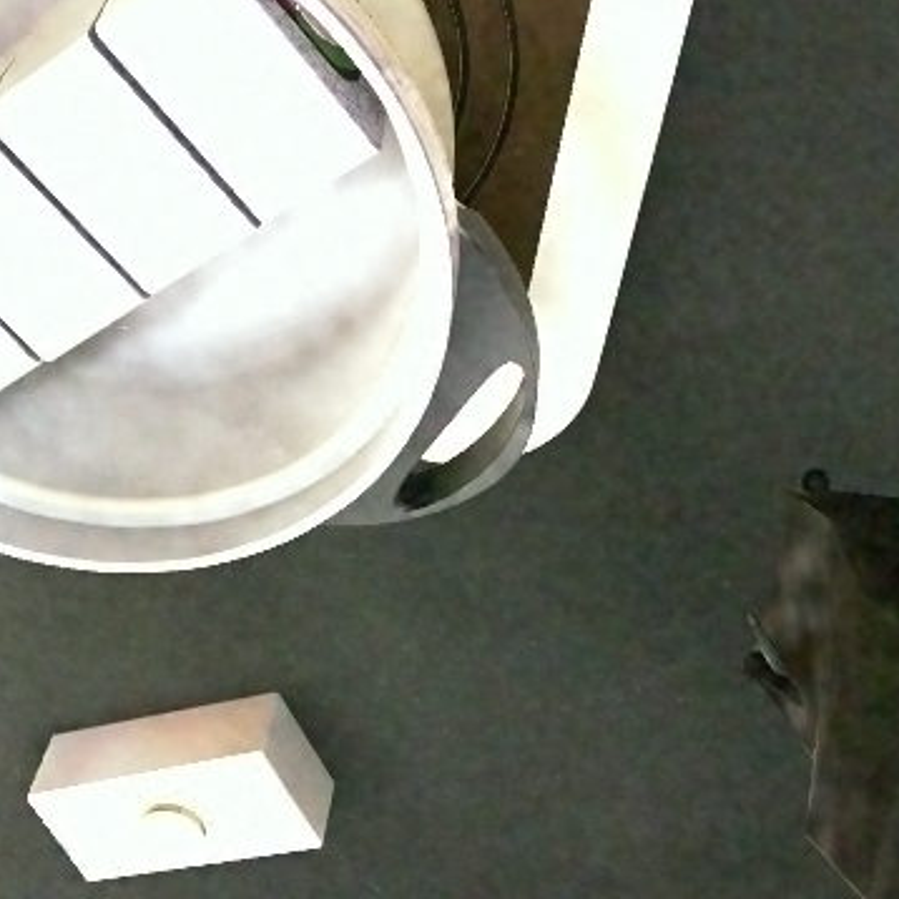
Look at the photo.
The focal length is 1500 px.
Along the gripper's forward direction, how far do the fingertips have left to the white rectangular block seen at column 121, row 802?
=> 24.5 centimetres ahead.
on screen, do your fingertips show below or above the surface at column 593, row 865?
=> In the image, the fingertips are above the surface at column 593, row 865.
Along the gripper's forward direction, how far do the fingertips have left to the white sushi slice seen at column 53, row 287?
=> 12.7 centimetres ahead.
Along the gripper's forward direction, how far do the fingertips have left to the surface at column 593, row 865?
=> 25.6 centimetres ahead.
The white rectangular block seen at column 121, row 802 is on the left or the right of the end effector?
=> Left, no doubt.
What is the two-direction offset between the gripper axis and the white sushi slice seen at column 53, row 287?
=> To center the white sushi slice seen at column 53, row 287 on the tool axis, the gripper moves 4.4 centimetres to the left and 1.2 centimetres down.
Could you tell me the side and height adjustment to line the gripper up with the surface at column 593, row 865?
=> 6.6 centimetres to the right and 20.7 centimetres down in the end effector's frame.
